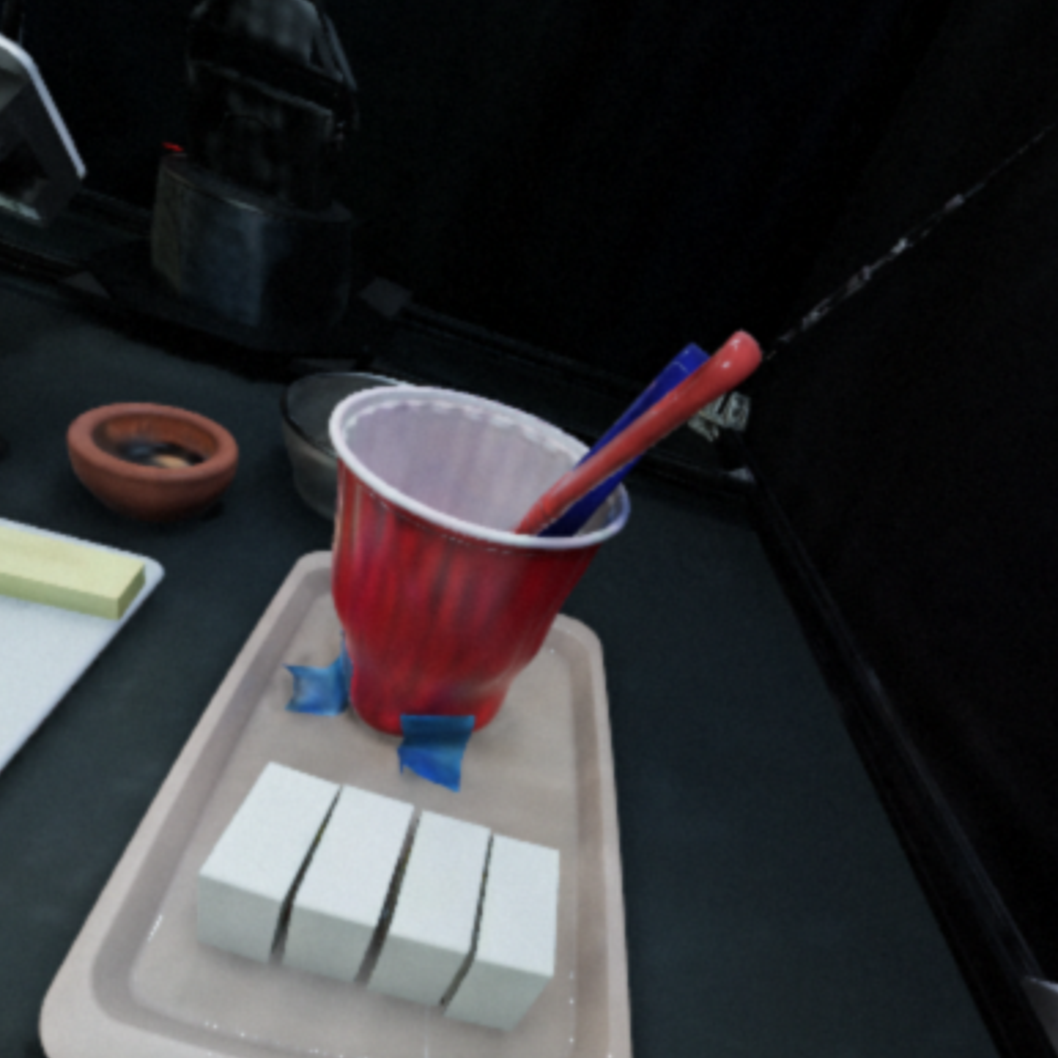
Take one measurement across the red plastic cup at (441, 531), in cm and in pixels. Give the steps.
Actual span ≈ 13.7 cm
Endpoints: (337, 714), (512, 408)
Apparent span = √((512 - 337)² + (714 - 408)²) = 353 px
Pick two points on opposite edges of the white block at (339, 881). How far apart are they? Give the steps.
Actual span ≈ 2.1 cm
Endpoints: (306, 871), (386, 897)
Apparent span = √((386 - 306)² + (897 - 871)²) = 84 px
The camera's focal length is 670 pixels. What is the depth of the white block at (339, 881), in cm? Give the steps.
Distance from the camera = focal length × actual span / apparent span = 670 × 2.1 / 84 = 16.8 cm
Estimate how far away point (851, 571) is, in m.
0.44
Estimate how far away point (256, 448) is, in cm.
39.2
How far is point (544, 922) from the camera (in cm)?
18.1
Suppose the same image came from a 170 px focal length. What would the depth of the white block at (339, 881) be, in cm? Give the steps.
Distance from the camera = focal length × actual span / apparent span = 170 × 2.1 / 84 = 4.2 cm
